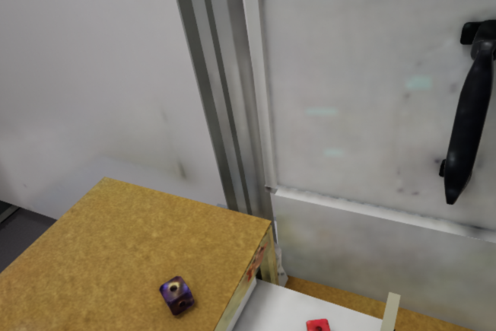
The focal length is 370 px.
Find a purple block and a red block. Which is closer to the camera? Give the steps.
Purple block: at (176, 302), depth ≈ 50.4 cm
Red block: at (320, 326), depth ≈ 56.3 cm
Comparison: 50.4 < 56.3
Answer: purple block
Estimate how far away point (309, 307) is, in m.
0.63
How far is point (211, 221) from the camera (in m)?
0.65
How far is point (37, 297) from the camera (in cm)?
58.8
